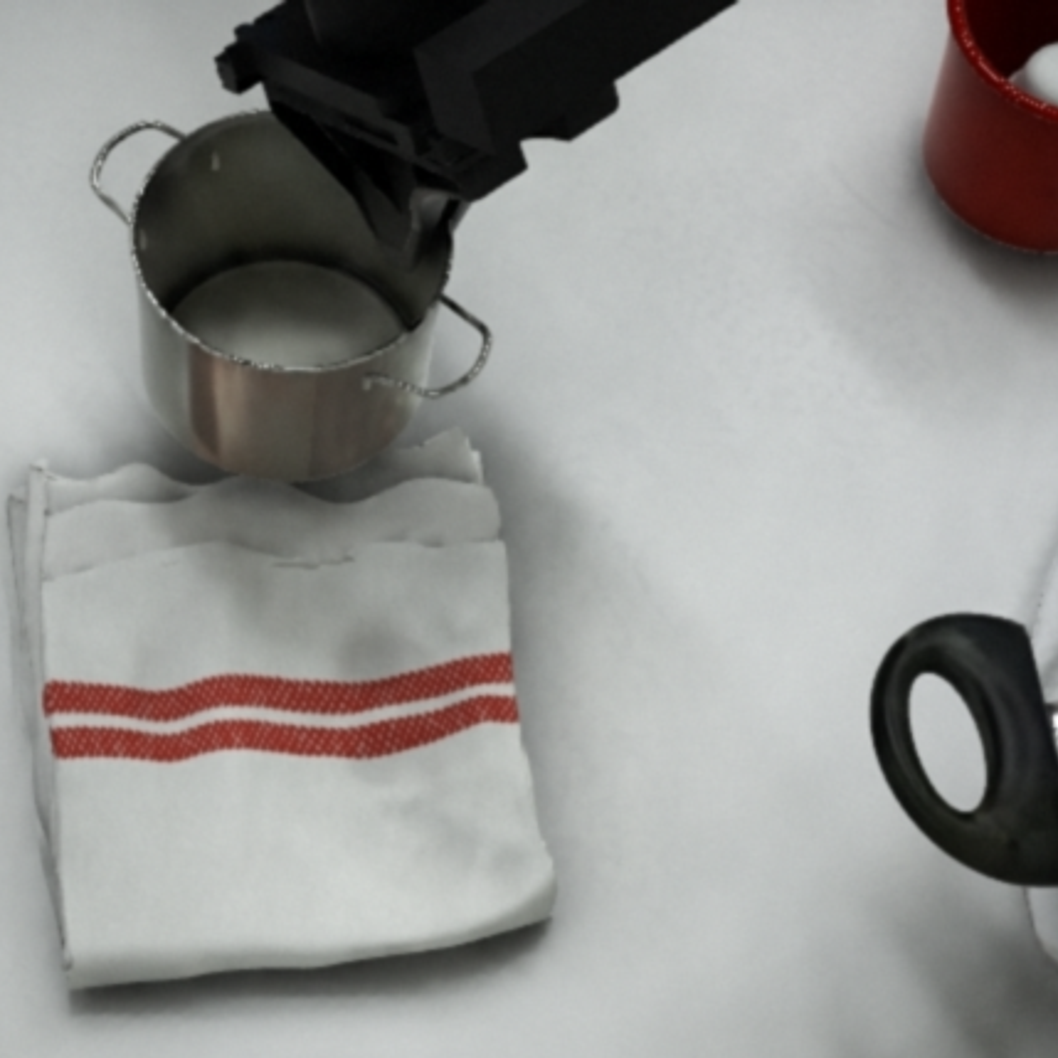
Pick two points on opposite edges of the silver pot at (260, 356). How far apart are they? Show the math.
Real size ≈ 11.1 cm
Opposite edges: (251, 111), (346, 470)
Size in the image = sqrt((346 - 251)^2 + (470 - 111)^2) = 371 px
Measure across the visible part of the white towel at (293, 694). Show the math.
Real size ≈ 14.7 cm
Opposite edges: (25, 737), (510, 660)
Size in the image = sqrt((510 - 25)^2 + (737 - 660)^2) = 491 px
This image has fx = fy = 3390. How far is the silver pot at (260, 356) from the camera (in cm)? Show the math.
Distance from the camera = focal length * real size / size in the image = 3390 * 11.1 / 371 = 101.4 cm
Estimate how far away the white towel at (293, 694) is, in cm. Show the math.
Distance from the camera = focal length * real size / size in the image = 3390 * 14.7 / 491 = 101.5 cm
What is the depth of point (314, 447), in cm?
101.0
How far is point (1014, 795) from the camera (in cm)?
90.7
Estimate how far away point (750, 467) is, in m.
1.089
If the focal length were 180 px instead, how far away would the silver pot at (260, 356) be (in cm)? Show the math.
Distance from the camera = focal length * real size / size in the image = 180 * 11.1 / 371 = 5.4 cm
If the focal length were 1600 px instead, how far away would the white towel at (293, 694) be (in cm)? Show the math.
Distance from the camera = focal length * real size / size in the image = 1600 * 14.7 / 491 = 47.9 cm
